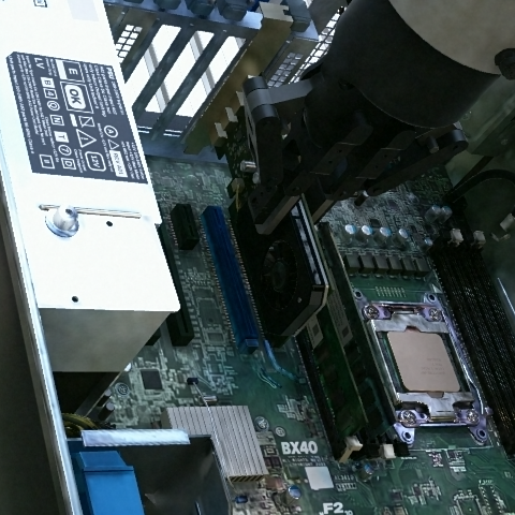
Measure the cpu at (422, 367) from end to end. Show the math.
Physical span ~ 4.8 cm
Edges: (408, 327), (433, 398)
Apparent span = sqrt((433 - 408)**2 + (398 - 327)**2) = 75 px
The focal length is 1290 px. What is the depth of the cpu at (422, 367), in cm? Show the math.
Depth = focal length * physical span / apparent span = 1290 * 4.8 / 75 = 82.6 cm
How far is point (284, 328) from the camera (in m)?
0.673
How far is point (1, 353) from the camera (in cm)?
49.2
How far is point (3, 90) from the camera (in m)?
0.534
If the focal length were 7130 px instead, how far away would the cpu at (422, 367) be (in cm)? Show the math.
Depth = focal length * physical span / apparent span = 7130 * 4.8 / 75 = 456.3 cm
